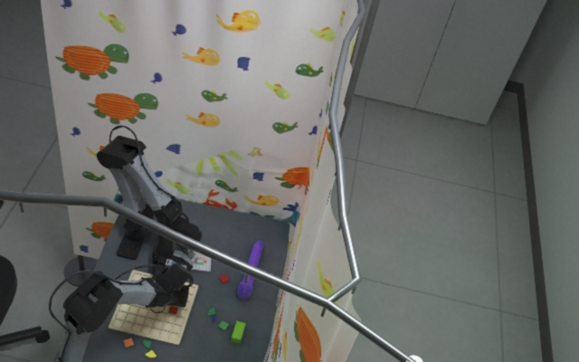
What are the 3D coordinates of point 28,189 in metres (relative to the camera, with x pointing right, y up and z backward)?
(-1.287, -0.042, -3.319)

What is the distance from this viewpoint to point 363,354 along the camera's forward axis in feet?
9.766

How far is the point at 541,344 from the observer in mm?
3147

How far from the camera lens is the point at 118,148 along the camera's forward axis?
6.732 ft

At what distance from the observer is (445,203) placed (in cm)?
368.8

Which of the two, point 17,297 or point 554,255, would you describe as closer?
point 17,297

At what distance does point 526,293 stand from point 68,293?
218.8cm

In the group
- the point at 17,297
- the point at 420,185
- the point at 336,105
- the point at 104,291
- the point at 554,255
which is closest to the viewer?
the point at 336,105

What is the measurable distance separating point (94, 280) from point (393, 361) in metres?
1.685

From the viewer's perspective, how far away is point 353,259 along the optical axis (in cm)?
92.5

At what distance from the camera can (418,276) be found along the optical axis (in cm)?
331.7

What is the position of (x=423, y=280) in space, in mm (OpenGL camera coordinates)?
(660, -487, -3307)

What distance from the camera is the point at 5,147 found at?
348.6 cm

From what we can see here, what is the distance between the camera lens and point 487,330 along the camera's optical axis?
316.0 centimetres

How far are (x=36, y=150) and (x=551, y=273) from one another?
2.663m

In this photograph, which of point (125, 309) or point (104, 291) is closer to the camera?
point (104, 291)

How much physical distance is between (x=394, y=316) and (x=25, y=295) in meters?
1.656

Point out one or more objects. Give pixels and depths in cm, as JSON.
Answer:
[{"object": "green block", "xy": [237, 330], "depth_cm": 209.2}]
